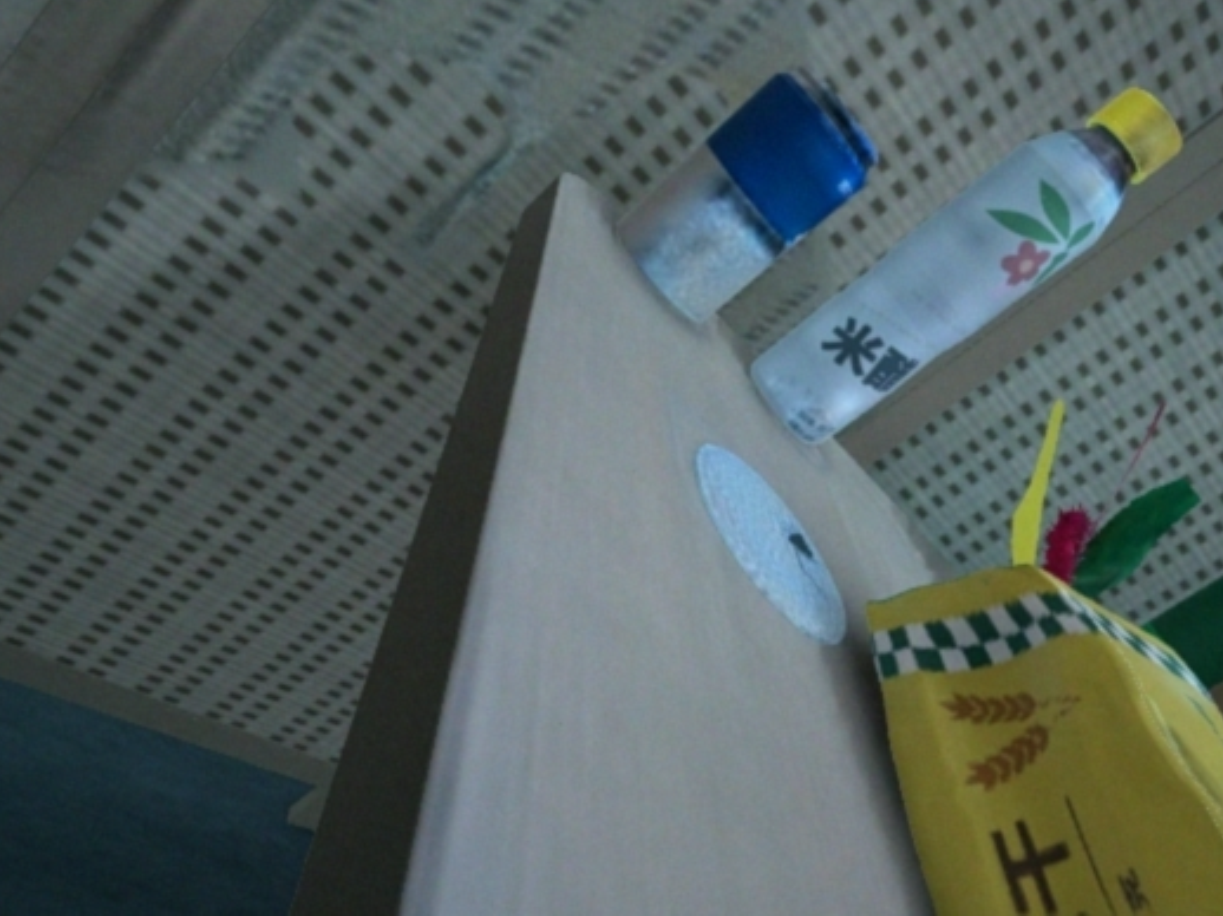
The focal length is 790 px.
The breadth of the white bottle at (851, 336) is about 0.055 metres.
The longest measurement of the white bottle at (851, 336) is around 0.188 metres.
From where the picture was taken, the white bottle at (851, 336) is about 0.370 metres away.
